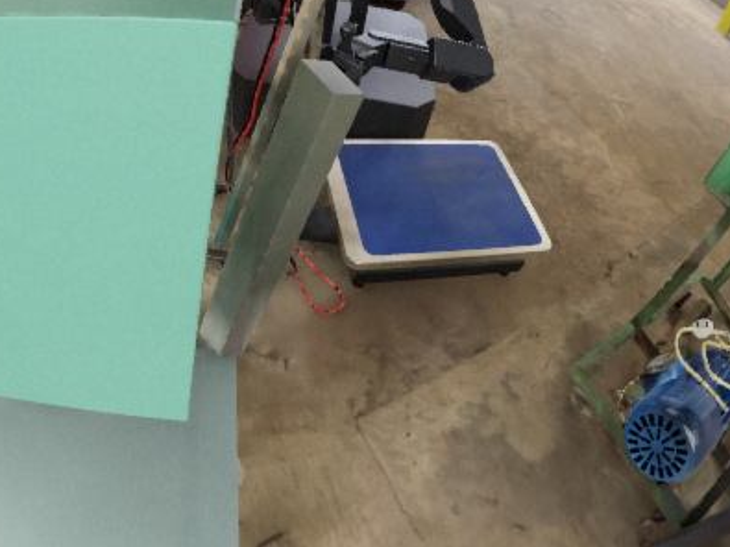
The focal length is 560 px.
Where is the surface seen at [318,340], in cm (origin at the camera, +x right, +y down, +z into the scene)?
(-10.4, 15.6, 127.5)

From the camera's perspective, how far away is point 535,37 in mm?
2533

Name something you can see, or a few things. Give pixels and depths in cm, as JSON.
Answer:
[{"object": "scale platform", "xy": [387, 198], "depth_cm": 136.7}, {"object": "pale green machine", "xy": [15, 239], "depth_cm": 25.2}]

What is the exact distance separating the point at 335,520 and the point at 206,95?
1.006 m

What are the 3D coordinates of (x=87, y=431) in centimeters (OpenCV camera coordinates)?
(-27.1, 16.8, 49.7)

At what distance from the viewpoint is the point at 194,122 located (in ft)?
0.680

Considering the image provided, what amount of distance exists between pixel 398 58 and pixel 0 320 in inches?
43.85

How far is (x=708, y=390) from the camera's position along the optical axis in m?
0.914

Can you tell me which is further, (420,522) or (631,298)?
(631,298)

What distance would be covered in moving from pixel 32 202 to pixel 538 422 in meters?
1.241

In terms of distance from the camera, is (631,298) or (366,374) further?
(631,298)

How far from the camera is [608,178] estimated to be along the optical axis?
6.267ft

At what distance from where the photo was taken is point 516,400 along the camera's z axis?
1285 mm

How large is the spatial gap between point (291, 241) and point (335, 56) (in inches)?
29.65

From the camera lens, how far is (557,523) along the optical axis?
111.2 centimetres

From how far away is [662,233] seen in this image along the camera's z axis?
70.25 inches

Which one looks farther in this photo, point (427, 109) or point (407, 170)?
point (427, 109)

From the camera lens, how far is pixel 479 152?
61.33 inches
